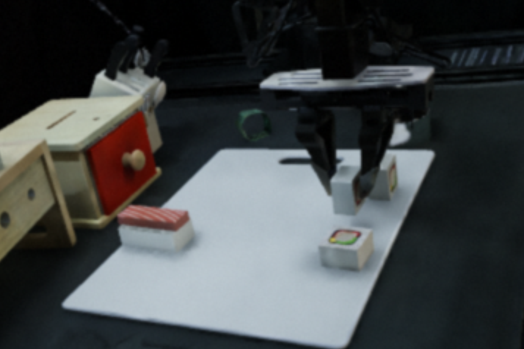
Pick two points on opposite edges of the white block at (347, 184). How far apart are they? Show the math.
Physical size ~ 4.8 cm
Opposite edges: (345, 165), (351, 215)
Size in the image = sqrt((351 - 345)**2 + (215 - 165)**2) = 50 px
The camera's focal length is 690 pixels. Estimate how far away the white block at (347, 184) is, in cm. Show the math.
Distance from the camera = focal length * physical size / size in the image = 690 * 4.8 / 50 = 66.2 cm
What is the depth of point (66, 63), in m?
1.207
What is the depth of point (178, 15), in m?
1.330
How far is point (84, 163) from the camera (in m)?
0.768
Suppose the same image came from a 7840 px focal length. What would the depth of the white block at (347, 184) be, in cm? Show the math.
Distance from the camera = focal length * physical size / size in the image = 7840 * 4.8 / 50 = 752.6 cm
